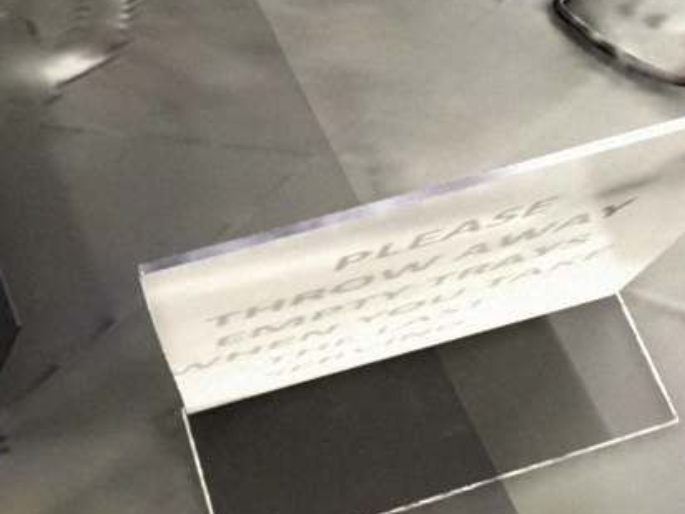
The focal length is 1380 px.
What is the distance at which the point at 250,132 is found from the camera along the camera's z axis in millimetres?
692

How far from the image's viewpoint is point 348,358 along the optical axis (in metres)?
0.597

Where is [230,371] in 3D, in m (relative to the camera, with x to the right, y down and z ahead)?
(-0.044, 0.045, 0.542)

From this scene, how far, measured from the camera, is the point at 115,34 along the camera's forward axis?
724 millimetres

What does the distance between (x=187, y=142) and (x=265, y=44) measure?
0.072m

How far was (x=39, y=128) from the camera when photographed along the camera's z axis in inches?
27.35

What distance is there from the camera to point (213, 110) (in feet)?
2.292

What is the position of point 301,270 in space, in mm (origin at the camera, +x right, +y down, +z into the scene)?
(-12, 4, 411)

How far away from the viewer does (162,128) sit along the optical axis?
2.276ft

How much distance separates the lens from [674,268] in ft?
2.129

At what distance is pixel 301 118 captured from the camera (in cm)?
69.5

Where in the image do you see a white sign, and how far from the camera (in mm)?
[305,388], 618 mm
